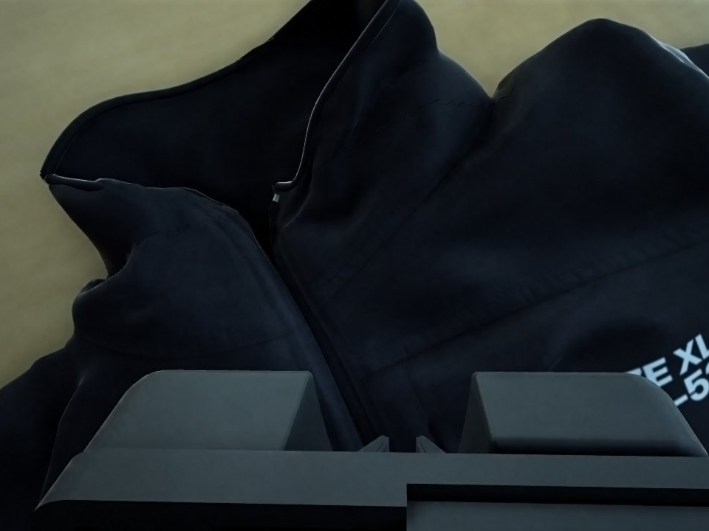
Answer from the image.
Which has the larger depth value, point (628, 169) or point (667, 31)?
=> point (667, 31)
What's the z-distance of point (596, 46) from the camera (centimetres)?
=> 16.4
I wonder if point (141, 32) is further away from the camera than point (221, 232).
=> Yes.
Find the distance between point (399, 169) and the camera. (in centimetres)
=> 16.7
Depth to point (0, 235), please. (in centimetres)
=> 22.3
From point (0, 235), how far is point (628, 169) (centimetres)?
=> 26.2
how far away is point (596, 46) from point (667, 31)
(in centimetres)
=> 11.4
